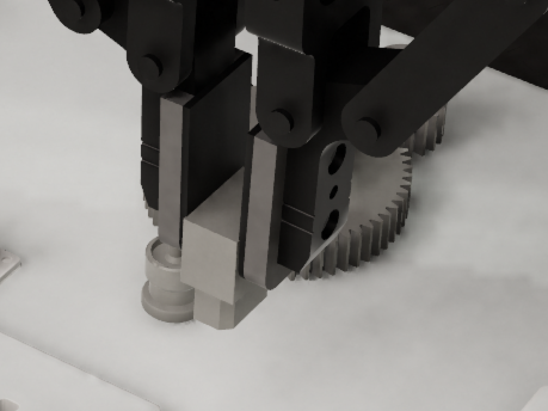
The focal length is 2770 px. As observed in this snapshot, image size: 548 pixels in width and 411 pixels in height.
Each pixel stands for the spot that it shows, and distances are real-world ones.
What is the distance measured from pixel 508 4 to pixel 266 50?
54 mm

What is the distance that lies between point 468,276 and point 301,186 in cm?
12.1

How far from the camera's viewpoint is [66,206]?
64.5 cm

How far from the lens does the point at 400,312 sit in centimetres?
62.2

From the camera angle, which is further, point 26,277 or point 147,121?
point 26,277

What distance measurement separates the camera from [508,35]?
1.535ft

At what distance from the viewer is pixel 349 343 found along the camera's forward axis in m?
0.613

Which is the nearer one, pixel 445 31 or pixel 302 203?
pixel 445 31

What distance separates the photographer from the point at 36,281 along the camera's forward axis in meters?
0.624

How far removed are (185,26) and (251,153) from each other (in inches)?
1.07

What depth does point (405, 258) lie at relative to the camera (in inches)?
25.08

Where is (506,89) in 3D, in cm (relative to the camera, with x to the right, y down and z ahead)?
(5.8, -2.9, 69.2)

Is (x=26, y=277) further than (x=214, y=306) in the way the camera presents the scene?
Yes

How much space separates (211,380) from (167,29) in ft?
0.374

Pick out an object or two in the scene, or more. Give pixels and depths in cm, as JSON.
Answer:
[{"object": "grey rectangular block", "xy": [211, 295], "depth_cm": 54.6}]

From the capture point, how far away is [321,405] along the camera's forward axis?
0.596 metres

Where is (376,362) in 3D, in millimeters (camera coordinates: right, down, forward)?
(23, 34, 608)

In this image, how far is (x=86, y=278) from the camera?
2.051 ft
